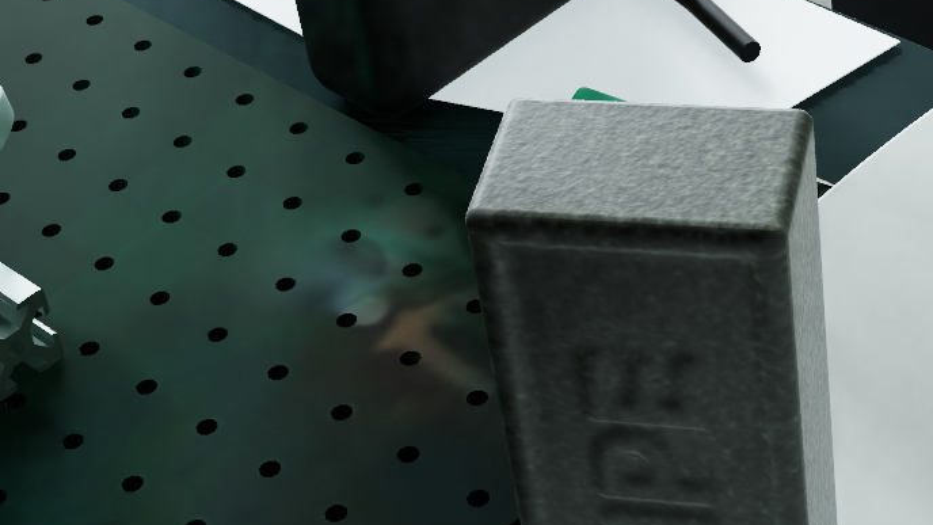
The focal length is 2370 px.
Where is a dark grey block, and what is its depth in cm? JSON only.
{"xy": [699, 240], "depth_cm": 35.2}
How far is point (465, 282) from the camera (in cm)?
65.6
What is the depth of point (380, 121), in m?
0.740
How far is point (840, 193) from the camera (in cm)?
54.8
